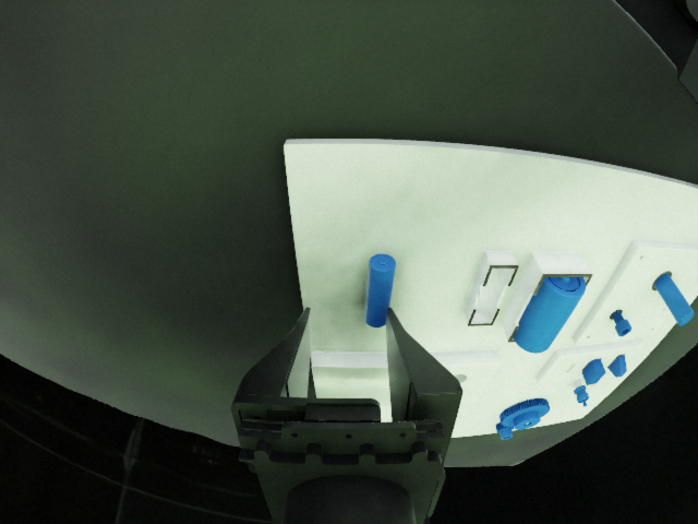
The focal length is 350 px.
Prompt: What distance is the blue gear wheel at (533, 409) from the camera at? (Unit: mm) Digits only.
Response: 335

Prompt: How far back from the lens is the large blue cylinder at (540, 330)? (Unit: mm) Digits only.
Response: 195

Prompt: Say the depth of the blue peg at (682, 305). (Unit: mm) Digits only.
Response: 169

Prompt: Determine whether the small blue block at (591, 369) is positioned farther from the camera than the thin blue rod at (377, 284). Reply YES or NO.
Response: YES.

Prompt: What is the distance between the blue peg at (682, 305) and the thin blue rod at (377, 284), measured point to point? (Unit: mm) Digits only.
Response: 230

Prompt: Pixel (95, 182) nearer to the lens than pixel (363, 521)? Reply YES or NO.
Response: NO.

Prompt: Quick sanity check: pixel (389, 195) more than 300 millimetres out from the camera? Reply YES or NO.
Response: NO.

Prompt: Checking: how far is pixel (326, 13) from my camera right now? (Unit: mm) Digits only.
Response: 118

